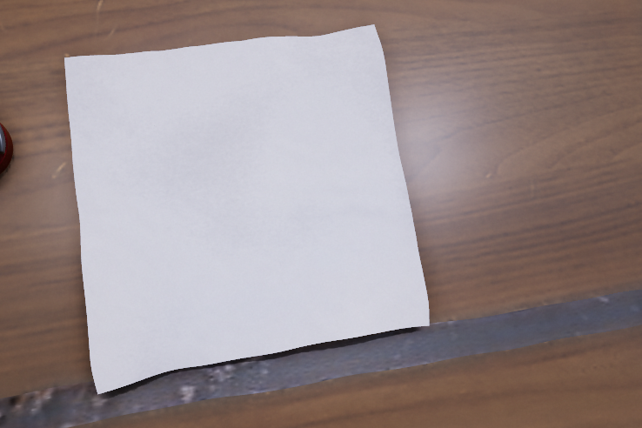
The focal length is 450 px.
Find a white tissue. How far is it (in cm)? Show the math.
Position in the image: (250, 150)
Opposite edges: (80, 225), (406, 190)
Span in pixels = sqrt((406 - 80)^2 + (225 - 190)^2) = 328 px
Physical span ≈ 14.9 cm
Depth = focal length * physical span / span in pixels = 450 * 14.9 / 328 = 20.4 cm
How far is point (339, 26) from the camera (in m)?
0.224
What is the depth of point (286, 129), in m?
0.213
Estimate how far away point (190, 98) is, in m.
0.213
